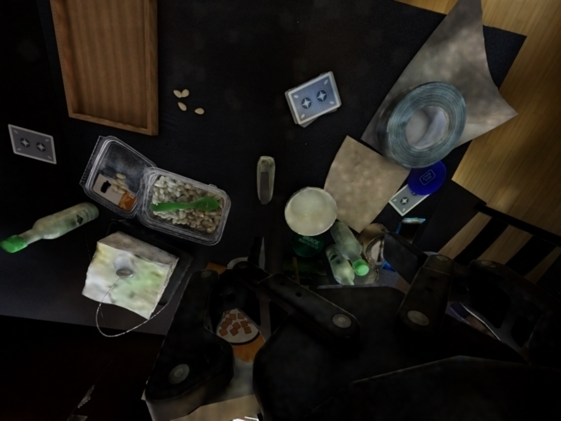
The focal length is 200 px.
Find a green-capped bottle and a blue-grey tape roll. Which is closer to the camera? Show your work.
Green-capped bottle: at (81, 215), depth: about 46.4 cm
Blue-grey tape roll: at (445, 97), depth: about 37.2 cm
Comparison: 37.2 < 46.4
Closer to the camera: blue-grey tape roll
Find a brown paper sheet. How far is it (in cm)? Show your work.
Position in the image: (350, 180)
Opposite edges: (340, 220), (378, 153)
Apparent size = sqrt((378 - 340)^2 + (220 - 153)^2) = 77 px
Actual size: about 17.9 cm
Distance = focal length * actual size / apparent size = 200 * 17.9 / 77 = 46.5 cm
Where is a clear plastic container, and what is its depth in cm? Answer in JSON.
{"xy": [169, 228], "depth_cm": 46.3}
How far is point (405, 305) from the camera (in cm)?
7.1
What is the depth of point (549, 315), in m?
0.070
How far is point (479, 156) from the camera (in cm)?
118.1
